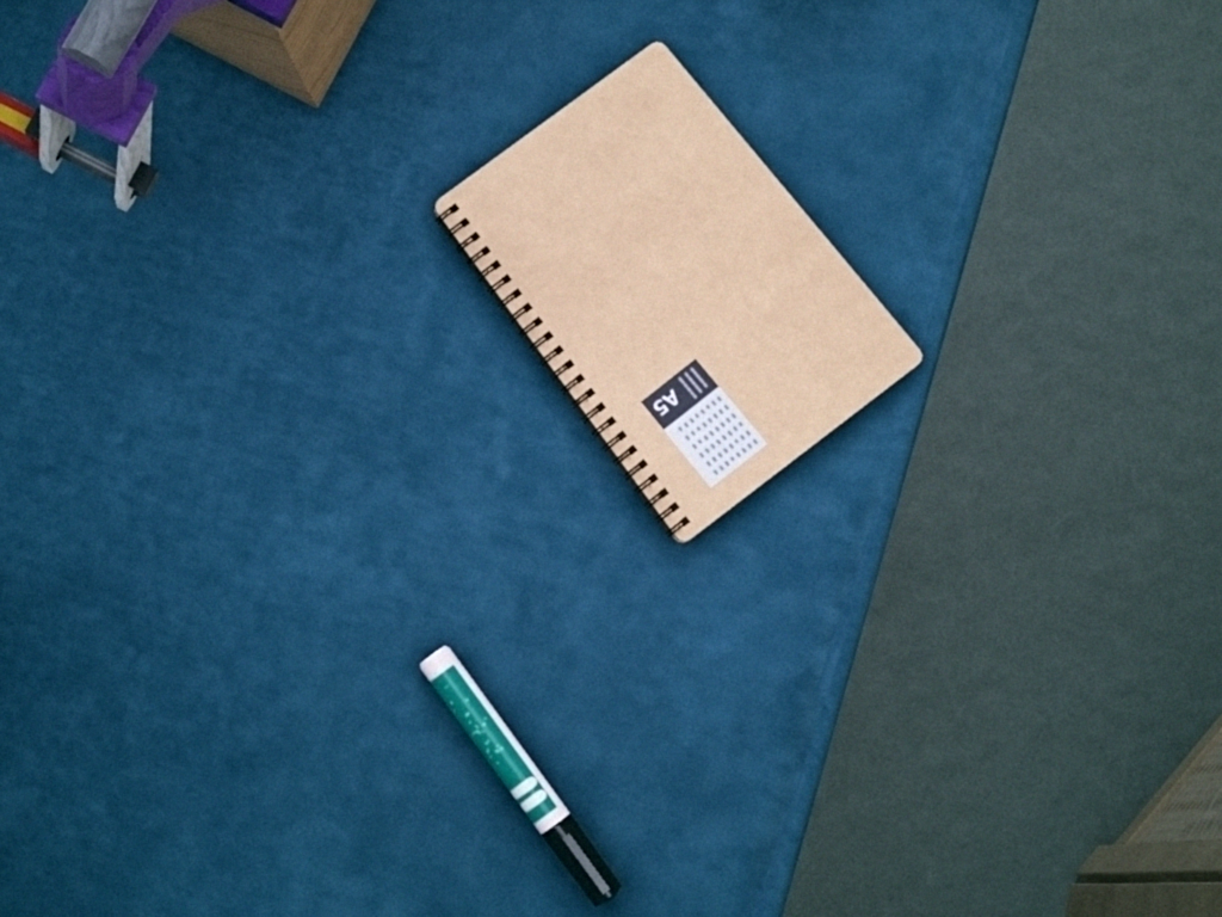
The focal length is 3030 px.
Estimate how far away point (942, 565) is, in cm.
233.4
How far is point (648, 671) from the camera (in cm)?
149.3
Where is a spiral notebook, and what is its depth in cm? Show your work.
Location: (658, 289)
Edges: (547, 120), (801, 453)
Span in the image = √((801 − 547)² + (453 − 120)²) = 419 px
Physical span ≈ 21.0 cm
Distance from the camera = focal length × physical span / span in the image = 3030 × 21.0 / 419 = 151.9 cm
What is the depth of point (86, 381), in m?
1.484
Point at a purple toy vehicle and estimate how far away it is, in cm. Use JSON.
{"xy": [298, 41], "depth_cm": 144.6}
